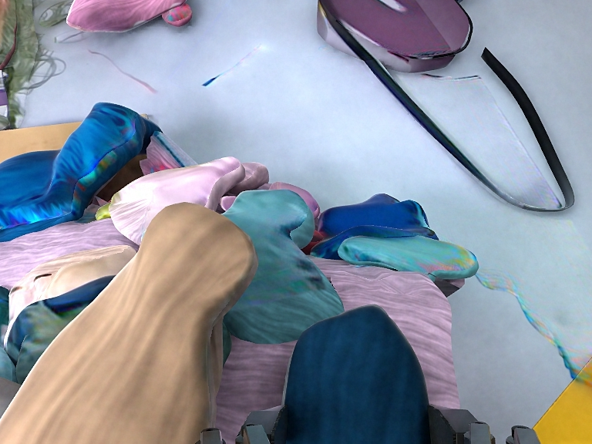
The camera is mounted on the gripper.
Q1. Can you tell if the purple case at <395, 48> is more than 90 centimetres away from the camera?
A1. Nope.

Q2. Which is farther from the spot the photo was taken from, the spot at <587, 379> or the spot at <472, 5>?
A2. The spot at <472, 5>.

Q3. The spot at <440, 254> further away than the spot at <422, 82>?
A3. Nope.

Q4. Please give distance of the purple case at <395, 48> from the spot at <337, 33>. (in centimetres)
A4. 8.4 centimetres.

